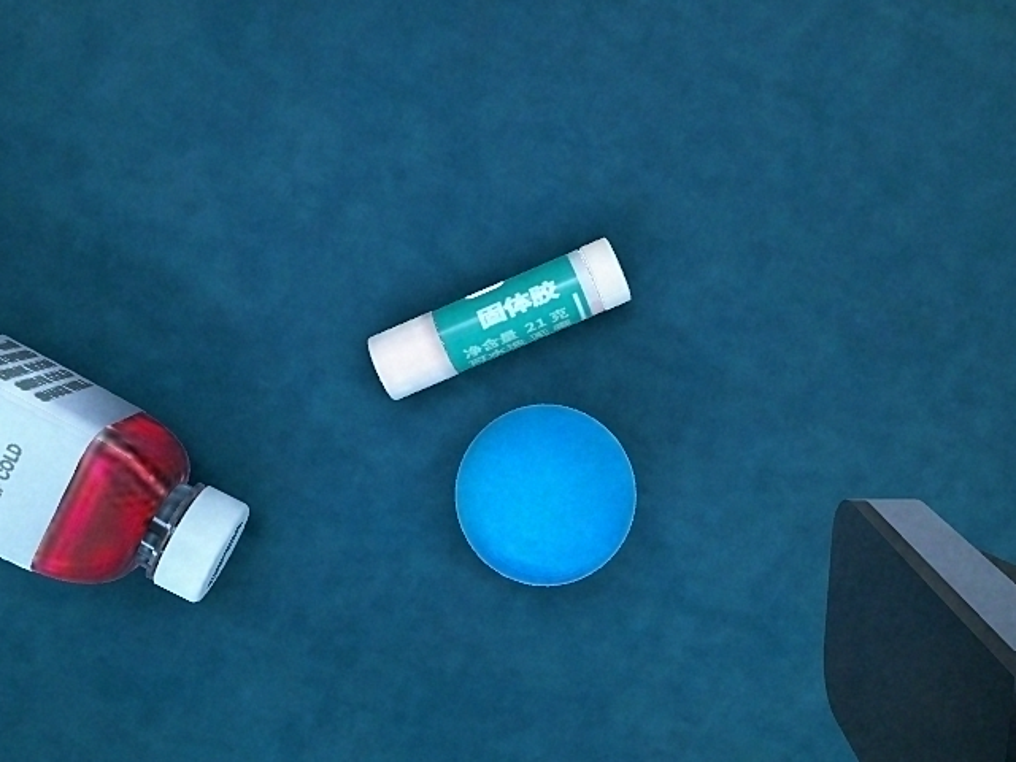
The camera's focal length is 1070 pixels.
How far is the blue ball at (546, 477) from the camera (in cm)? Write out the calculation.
True size ≈ 6.2 cm
Edge pixels: (546, 405), (546, 585)
Size in pixels = 585 - 405 = 180 px
Distance from the camera = focal length · true size / size in pixels = 1070 · 6.2 / 180 = 36.9 cm
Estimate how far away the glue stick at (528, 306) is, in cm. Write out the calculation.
True size ≈ 6.8 cm
Edge pixels: (443, 343), (620, 267)
Size in pixels = √((620 - 443)² + (343 - 267)²) = 193 px
Distance from the camera = focal length · true size / size in pixels = 1070 · 6.8 / 193 = 37.7 cm
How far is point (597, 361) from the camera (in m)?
0.408
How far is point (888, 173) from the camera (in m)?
0.397
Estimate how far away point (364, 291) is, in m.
0.405
